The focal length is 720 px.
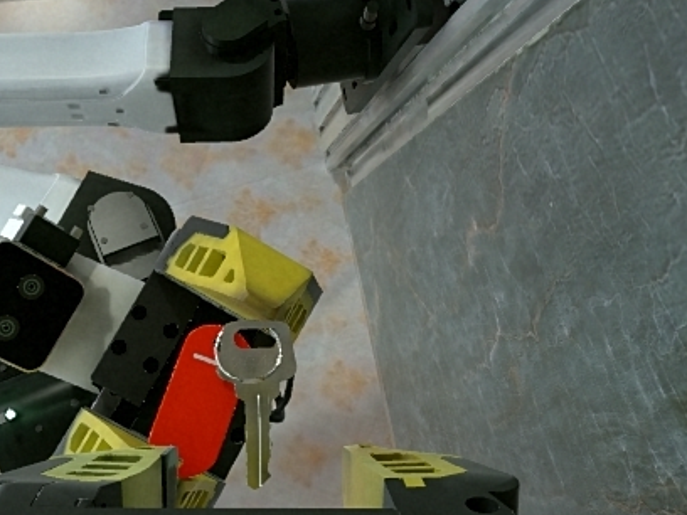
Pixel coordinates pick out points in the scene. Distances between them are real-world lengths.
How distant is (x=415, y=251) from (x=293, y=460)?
348 millimetres

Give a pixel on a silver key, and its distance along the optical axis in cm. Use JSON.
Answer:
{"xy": [234, 357], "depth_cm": 22.2}

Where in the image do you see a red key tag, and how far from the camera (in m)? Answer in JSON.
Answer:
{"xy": [201, 413], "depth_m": 0.219}

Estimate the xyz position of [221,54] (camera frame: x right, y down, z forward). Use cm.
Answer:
(-7.7, -12.8, 45.3)

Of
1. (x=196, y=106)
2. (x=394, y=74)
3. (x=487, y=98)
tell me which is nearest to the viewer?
(x=487, y=98)

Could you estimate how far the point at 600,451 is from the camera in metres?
0.36

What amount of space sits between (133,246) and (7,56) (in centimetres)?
18.7

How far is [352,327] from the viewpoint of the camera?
0.84m

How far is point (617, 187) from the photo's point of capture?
30.6cm

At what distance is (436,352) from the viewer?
0.57 meters

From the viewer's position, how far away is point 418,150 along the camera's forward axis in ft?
1.73

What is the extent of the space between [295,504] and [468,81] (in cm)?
54.2

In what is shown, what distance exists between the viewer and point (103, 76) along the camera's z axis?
453 mm

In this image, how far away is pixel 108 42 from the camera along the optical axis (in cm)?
46.6

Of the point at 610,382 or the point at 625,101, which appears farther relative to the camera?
the point at 610,382

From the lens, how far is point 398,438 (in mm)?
755

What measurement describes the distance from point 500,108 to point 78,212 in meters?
0.24

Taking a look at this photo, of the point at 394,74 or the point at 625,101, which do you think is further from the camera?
the point at 394,74

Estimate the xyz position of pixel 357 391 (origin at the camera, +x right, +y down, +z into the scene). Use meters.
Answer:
(0.016, 0.153, 0.834)
